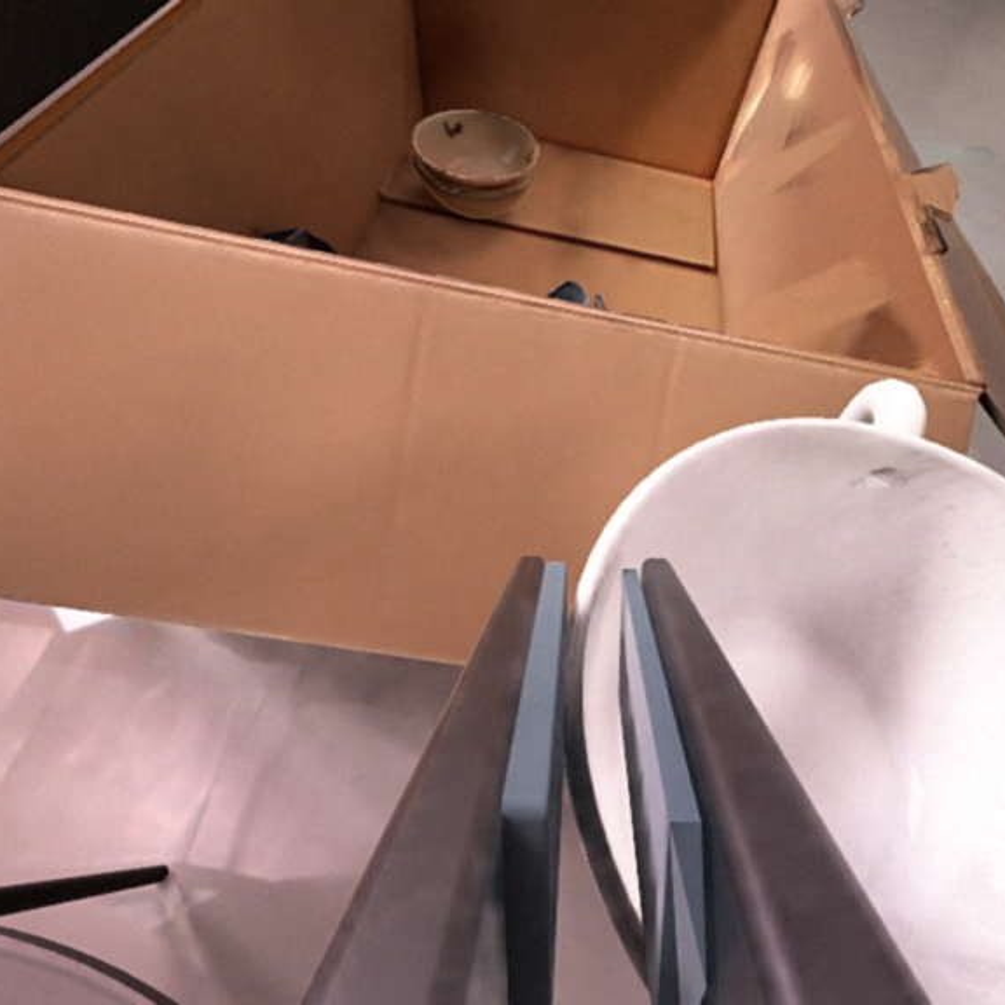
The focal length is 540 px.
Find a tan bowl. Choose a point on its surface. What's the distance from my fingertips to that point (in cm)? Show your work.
Where the fingertips would meet: pixel (592, 632), depth ≈ 7.8 cm
Tan bowl: pixel (449, 145), depth ≈ 59.4 cm
Forward = object depth − fingertip depth = 59.4 − 7.8 = 51.6 cm
Right of the fingertips ≈ -14.3 cm
Down from the fingertips ≈ -41.5 cm
Total distance = √(forward² + right² + down²) = √(51.6² + (-14.3)² + (-41.5)²) = 67.7 cm
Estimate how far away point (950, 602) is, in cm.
10.3
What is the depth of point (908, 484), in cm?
9.5
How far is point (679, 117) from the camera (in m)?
0.668
